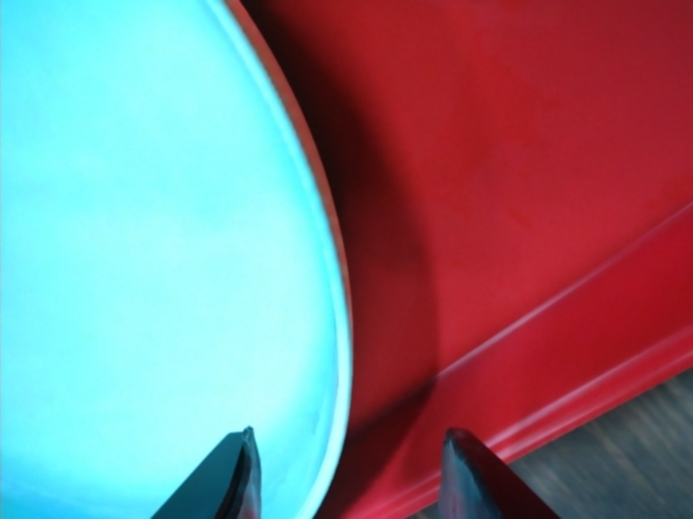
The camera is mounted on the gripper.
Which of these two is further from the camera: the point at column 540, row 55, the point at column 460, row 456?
When the point at column 540, row 55 and the point at column 460, row 456 are compared by camera distance, the farther is the point at column 540, row 55.

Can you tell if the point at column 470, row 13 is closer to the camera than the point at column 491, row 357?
Yep

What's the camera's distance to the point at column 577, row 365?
Measured from the camera, the point at column 577, row 365 is 10.6 centimeters away.

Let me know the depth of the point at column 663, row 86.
The point at column 663, row 86 appears at a camera distance of 9.5 centimeters.

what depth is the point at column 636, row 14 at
Relative to the camera, the point at column 636, row 14 sits at a depth of 9.3 centimeters.

